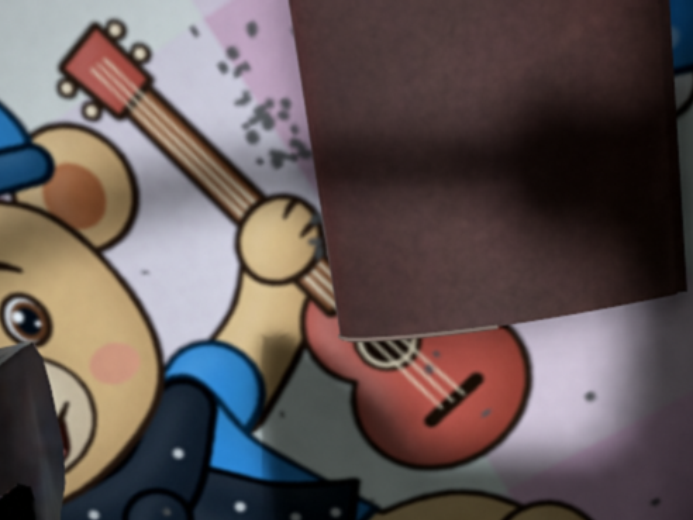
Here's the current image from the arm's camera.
<question>How far does the hand have to reach forward to get level with the spot at x=317, y=154 (cm)? Reply in plain English.</question>
<answer>That'd be 4.6 cm.</answer>
<question>How far does the hand have to reach forward to get level with the spot at x=392, y=113 (cm)? Reply in plain English.</question>
<answer>That'd be 4.4 cm.</answer>
<question>For alignment with the spot at x=317, y=154, is a rightward move of the end effector required?</question>
<answer>No.</answer>
<question>sideways + vertical offset from gripper axis to the spot at x=392, y=113
Measure in cm. Reply in plain English.</question>
<answer>Shift it 0.2 cm to the left and 1.1 cm up.</answer>
